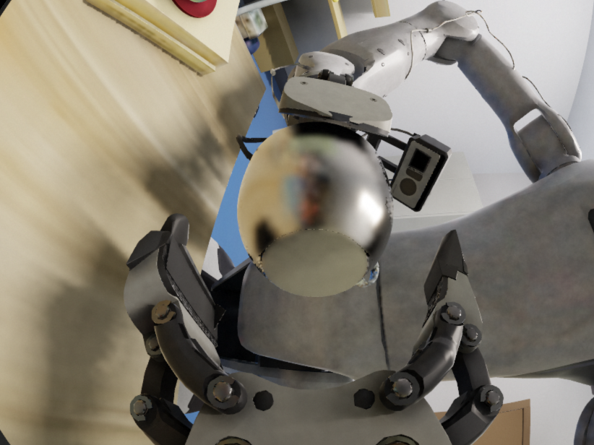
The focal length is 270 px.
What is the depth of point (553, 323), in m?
0.196
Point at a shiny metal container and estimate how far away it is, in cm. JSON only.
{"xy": [293, 227], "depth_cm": 9.8}
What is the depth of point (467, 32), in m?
0.336
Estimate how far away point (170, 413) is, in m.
0.062
